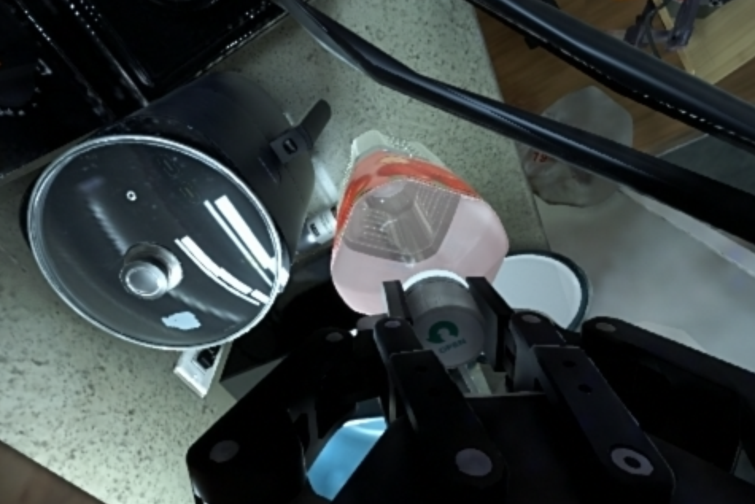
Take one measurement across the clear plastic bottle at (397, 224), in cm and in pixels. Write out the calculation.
Physical size ≈ 9.4 cm
Endpoints: (337, 218), (506, 237)
Size in pixels = sqrt((506 - 337)^2 + (237 - 218)^2) = 170 px
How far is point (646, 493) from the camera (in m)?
0.058
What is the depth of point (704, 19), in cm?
59.4
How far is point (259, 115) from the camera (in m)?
0.517
